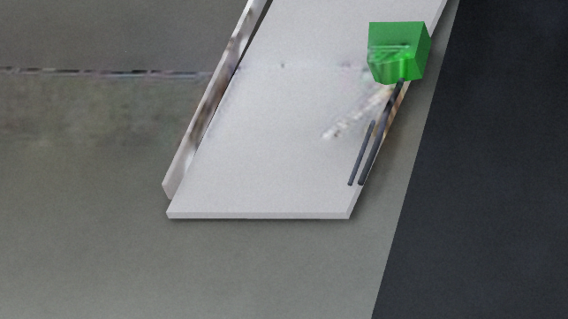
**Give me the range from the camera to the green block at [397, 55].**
about 406 cm

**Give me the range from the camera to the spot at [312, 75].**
about 413 cm

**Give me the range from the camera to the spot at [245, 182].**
about 405 cm

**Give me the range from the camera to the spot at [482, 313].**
about 366 cm

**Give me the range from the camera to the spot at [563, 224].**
about 370 cm

